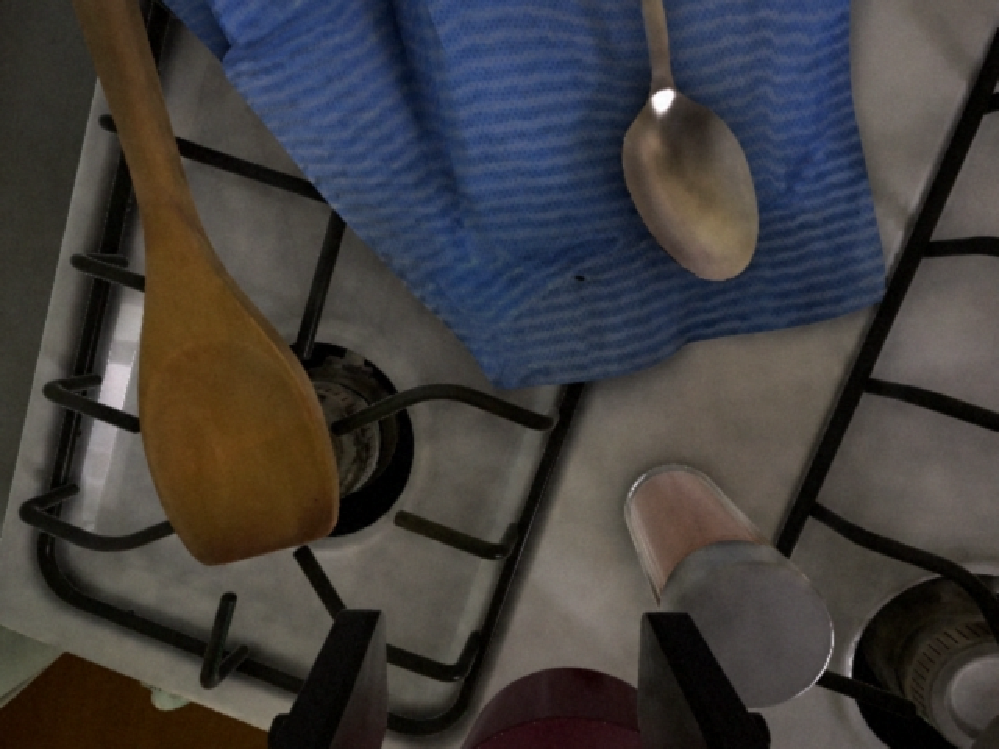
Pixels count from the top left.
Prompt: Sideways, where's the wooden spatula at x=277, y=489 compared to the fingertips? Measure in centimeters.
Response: 9.0 centimeters to the left to line up with the wooden spatula at x=277, y=489.

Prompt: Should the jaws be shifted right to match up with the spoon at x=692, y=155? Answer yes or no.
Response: Yes.

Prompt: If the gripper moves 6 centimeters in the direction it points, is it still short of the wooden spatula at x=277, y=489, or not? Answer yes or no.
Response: Yes.

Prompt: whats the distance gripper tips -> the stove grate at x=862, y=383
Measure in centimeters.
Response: Distance is 19.9 centimeters.

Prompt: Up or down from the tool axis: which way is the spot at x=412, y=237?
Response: To aim directly at the spot at x=412, y=237, the end effector must shift, in its own frame, up.

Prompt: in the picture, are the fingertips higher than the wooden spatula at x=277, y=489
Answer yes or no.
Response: No.

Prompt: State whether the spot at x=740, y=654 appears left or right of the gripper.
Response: Pretty sure it's right.

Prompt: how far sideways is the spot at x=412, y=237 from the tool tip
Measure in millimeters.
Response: I'd say 35 millimeters to the left.

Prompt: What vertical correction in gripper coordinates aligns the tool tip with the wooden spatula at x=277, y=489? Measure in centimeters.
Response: The up/down move of the end effector in its own frame that lines it up with the wooden spatula at x=277, y=489 is 1.6 centimeters down.

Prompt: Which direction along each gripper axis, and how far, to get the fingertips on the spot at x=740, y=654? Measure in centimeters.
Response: Using the gripper's own axes, the move from the fingertips to the spot at x=740, y=654 is 6.2 centimeters to the right, 3.5 centimeters down and 4.6 centimeters forward.

